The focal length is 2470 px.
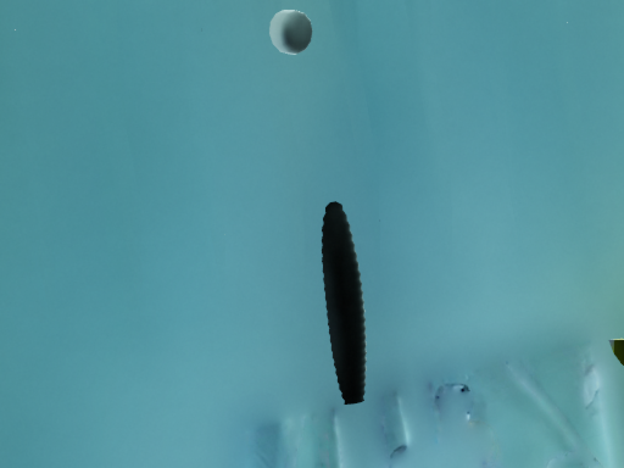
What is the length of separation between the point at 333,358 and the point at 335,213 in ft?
0.20

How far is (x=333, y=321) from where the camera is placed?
1.02 m

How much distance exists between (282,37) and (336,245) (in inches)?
3.50

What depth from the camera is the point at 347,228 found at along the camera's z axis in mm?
1022

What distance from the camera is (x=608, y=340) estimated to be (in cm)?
111.4

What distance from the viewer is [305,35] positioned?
1005 millimetres

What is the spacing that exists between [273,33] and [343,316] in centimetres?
11.9

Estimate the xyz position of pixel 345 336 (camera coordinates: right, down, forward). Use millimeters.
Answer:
(14, 42, 1017)

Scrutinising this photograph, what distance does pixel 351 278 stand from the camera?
101.7 centimetres

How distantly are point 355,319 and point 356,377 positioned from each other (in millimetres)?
24

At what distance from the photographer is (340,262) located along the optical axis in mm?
1016

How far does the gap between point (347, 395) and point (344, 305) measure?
38 mm

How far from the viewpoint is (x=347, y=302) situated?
1.02 meters

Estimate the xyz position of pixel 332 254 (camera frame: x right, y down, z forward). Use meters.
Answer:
(0.008, 0.008, 1.016)

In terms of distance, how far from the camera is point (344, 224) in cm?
102.0

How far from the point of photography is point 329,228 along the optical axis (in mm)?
1016

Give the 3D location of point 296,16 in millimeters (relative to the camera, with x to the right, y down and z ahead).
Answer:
(-6, -88, 1001)

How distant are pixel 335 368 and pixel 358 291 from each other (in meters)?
0.03
